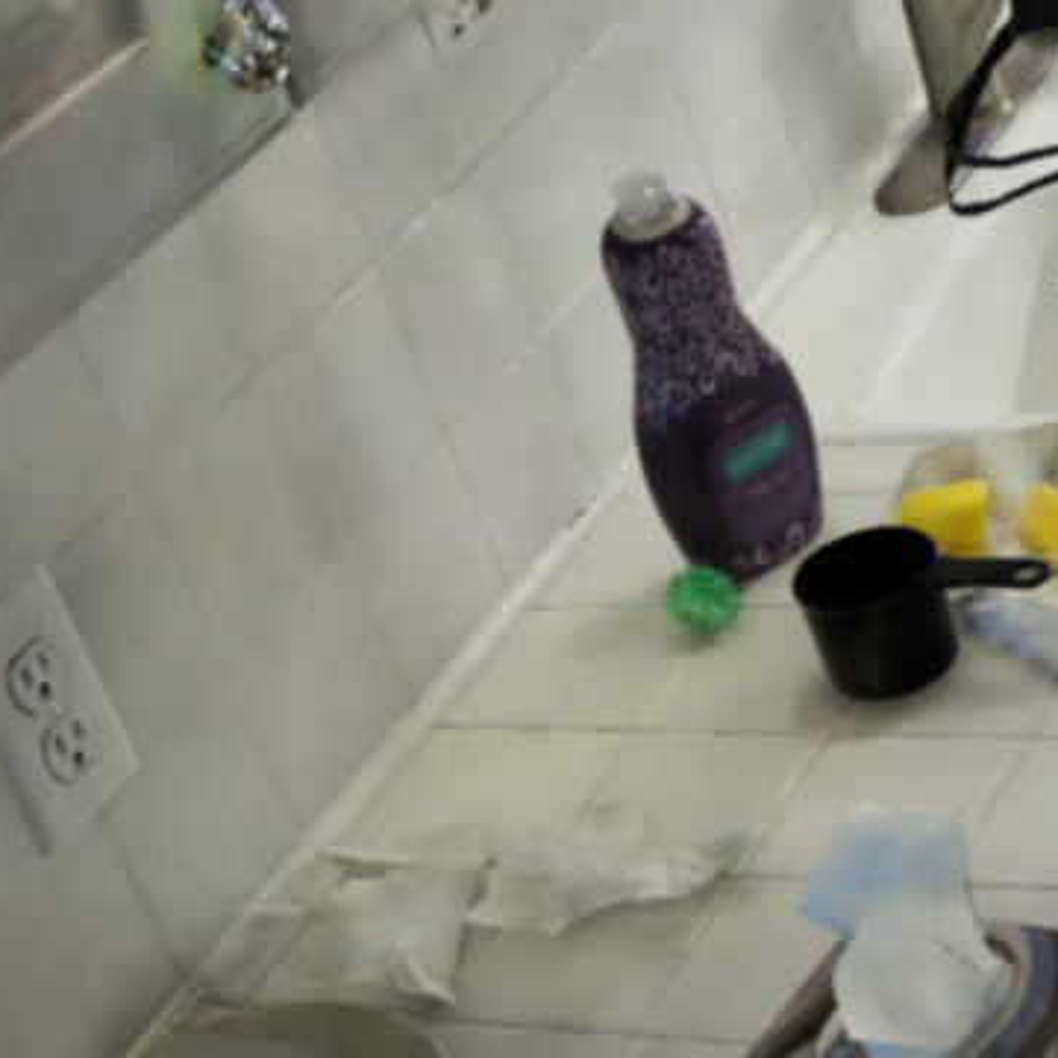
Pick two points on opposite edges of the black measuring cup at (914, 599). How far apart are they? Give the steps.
Real size ≈ 11.1 cm
Endpoints: (814, 641), (1016, 558)
Size in the image = √((1016 − 814)² + (641 − 558)²) = 218 px
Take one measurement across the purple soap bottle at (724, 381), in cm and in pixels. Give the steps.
Real size ≈ 9.2 cm
Endpoints: (631, 413), (787, 361)
Size in the image = √((787 − 631)² + (413 − 361)²) = 164 px
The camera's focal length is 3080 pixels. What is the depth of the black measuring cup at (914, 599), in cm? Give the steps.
Depth = focal length × real size ÷ size in the image = 3080 × 11.1 ÷ 218 = 156.8 cm
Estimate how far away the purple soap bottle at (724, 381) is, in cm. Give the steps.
Depth = focal length × real size ÷ size in the image = 3080 × 9.2 ÷ 164 = 172.8 cm
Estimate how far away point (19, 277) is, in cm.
95.3
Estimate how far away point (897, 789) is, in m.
1.49
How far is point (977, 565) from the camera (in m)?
1.53
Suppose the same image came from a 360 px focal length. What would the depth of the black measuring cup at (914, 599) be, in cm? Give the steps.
Depth = focal length × real size ÷ size in the image = 360 × 11.1 ÷ 218 = 18.3 cm
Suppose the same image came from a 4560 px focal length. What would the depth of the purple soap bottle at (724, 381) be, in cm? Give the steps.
Depth = focal length × real size ÷ size in the image = 4560 × 9.2 ÷ 164 = 255.8 cm
